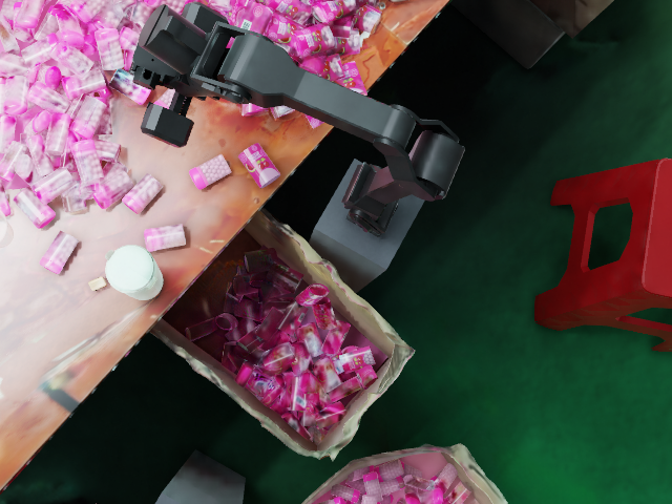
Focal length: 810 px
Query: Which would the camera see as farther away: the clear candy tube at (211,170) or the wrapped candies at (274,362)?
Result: the wrapped candies
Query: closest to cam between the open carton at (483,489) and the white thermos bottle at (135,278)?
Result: the white thermos bottle
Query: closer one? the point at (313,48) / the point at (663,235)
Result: the point at (313,48)
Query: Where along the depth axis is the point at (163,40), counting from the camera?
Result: approximately 3.0 ft
